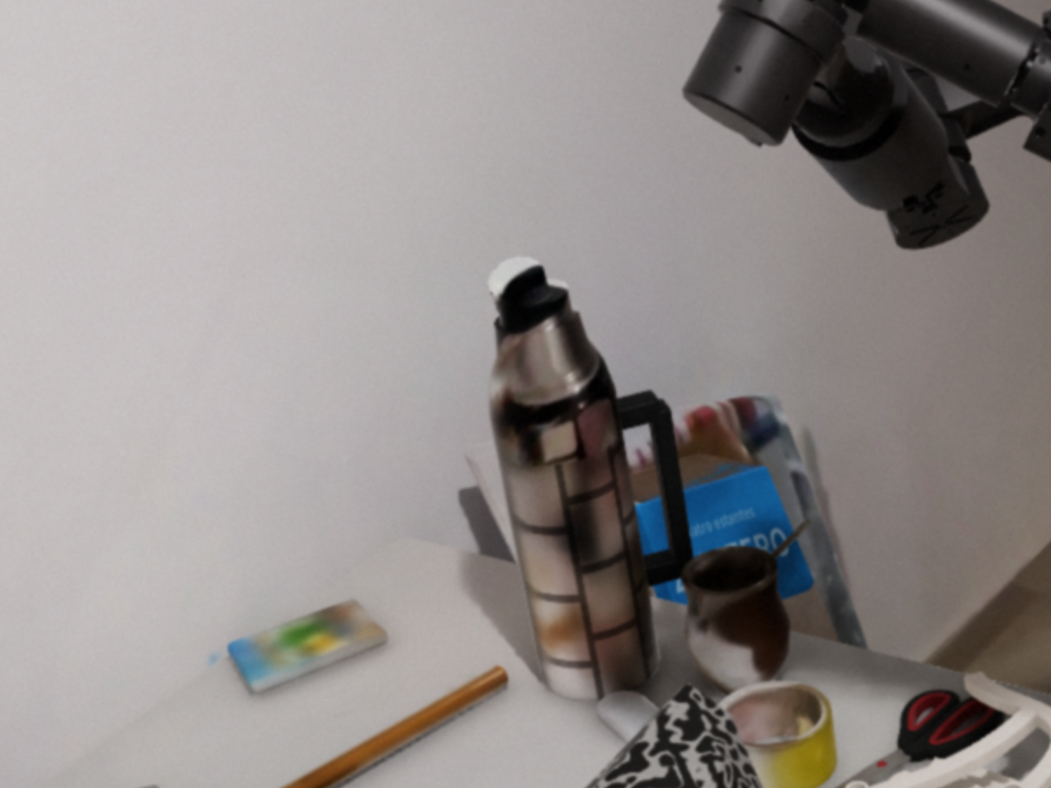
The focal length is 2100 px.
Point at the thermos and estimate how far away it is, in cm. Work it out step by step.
Pixel: (599, 607)
Edges: (508, 516), (682, 482)
Size in pixels = √((682 - 508)² + (516 - 482)²) = 177 px
Physical size ≈ 14.4 cm
Depth = focal length × physical size / size in pixels = 2100 × 14.4 / 177 = 170.8 cm
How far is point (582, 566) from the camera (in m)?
1.659
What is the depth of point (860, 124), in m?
1.169
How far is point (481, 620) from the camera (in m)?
1.867
